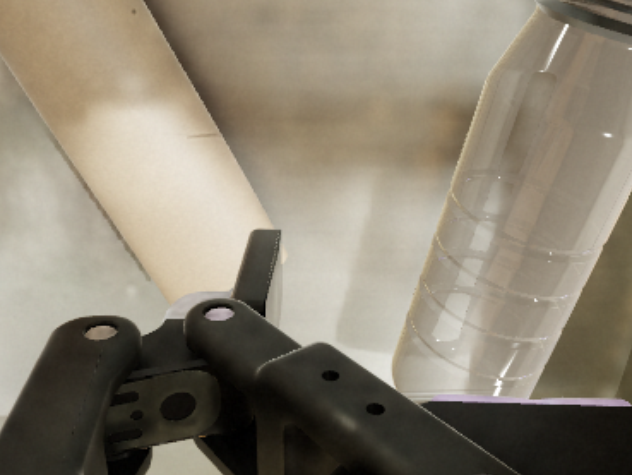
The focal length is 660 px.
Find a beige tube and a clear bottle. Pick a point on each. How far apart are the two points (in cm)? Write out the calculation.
Beige tube: pixel (72, 30), depth ≈ 23.0 cm
Clear bottle: pixel (511, 184), depth ≈ 24.6 cm
Offset across the image ≈ 16.5 cm
Depth offset = 24.6 - 23.0 = 1.6 cm
Total distance = √(offset across the image² + depth offset²) = √(16.5² + 1.6²) = 16.6 cm
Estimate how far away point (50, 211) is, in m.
0.306
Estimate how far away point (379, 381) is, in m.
0.090
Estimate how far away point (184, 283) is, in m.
0.294
